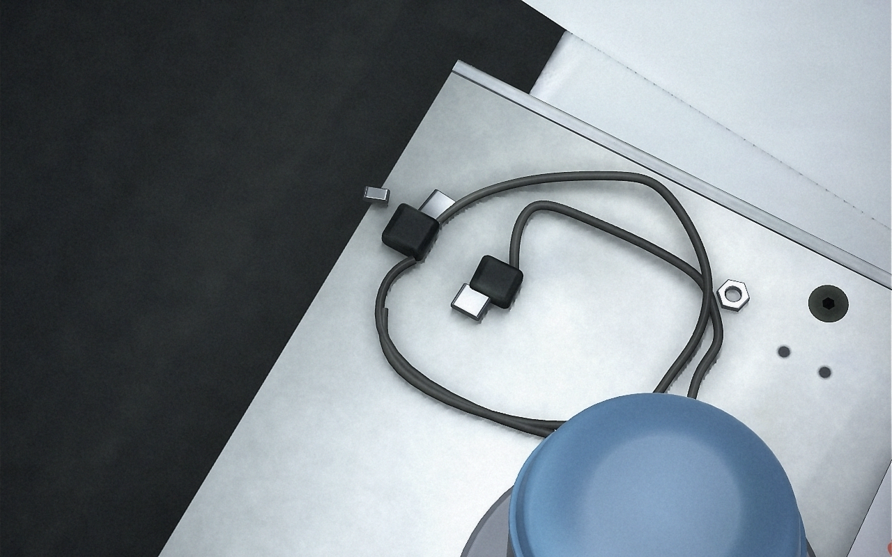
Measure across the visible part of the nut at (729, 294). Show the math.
Physical size ≈ 1.5 cm
Edge pixels: (716, 291), (749, 299)
Apparent size = √((749 - 716)² + (299 - 291)²) = 34 px
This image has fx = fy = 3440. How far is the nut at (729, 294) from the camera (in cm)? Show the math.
Distance from the camera = focal length · physical size / apparent size = 3440 · 1.5 / 34 = 151.8 cm
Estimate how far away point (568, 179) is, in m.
1.502
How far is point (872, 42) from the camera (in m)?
1.754
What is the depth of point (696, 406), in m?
1.318
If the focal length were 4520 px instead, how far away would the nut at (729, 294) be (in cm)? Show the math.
Distance from the camera = focal length · physical size / apparent size = 4520 · 1.5 / 34 = 199.4 cm
